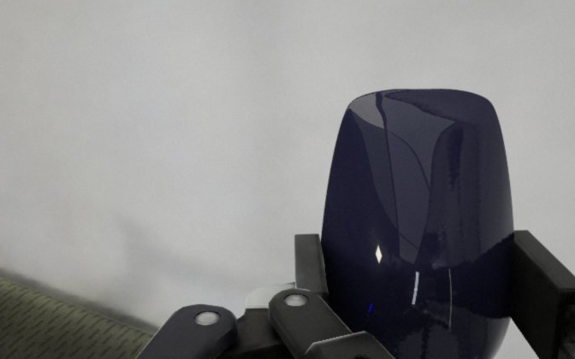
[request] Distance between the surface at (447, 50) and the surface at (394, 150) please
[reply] about 9.5 inches
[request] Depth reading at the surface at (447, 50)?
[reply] about 14.5 inches
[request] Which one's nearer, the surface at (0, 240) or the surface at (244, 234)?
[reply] the surface at (244, 234)
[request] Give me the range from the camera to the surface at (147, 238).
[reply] about 22.8 inches
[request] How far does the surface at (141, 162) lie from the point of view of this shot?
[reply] about 21.0 inches
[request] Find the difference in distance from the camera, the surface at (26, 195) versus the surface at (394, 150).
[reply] about 19.0 inches
